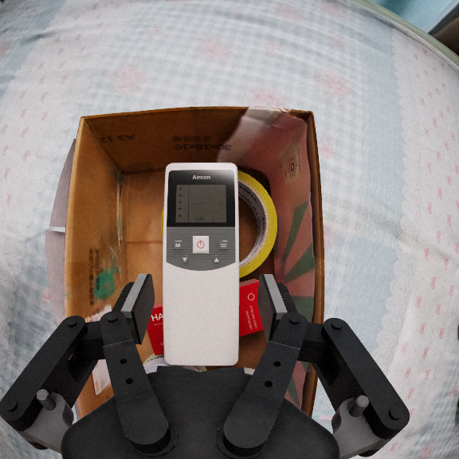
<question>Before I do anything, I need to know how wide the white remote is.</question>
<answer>5.4 centimetres</answer>
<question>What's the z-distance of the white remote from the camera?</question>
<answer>18.1 centimetres</answer>
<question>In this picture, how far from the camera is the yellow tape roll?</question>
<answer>20.1 centimetres</answer>
